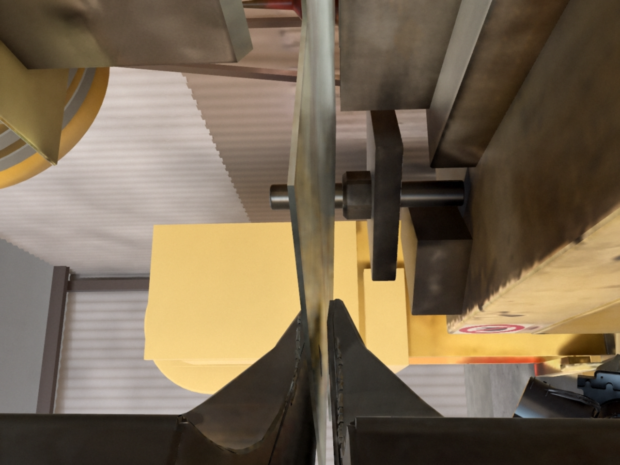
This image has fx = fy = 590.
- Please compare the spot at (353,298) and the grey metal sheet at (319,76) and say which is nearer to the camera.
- the grey metal sheet at (319,76)
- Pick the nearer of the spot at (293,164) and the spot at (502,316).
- the spot at (293,164)
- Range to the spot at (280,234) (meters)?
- 2.014 metres
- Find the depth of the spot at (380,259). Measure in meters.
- 0.332 metres
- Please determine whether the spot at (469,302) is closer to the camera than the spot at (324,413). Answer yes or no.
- no
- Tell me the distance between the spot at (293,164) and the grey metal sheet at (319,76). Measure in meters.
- 0.076 metres
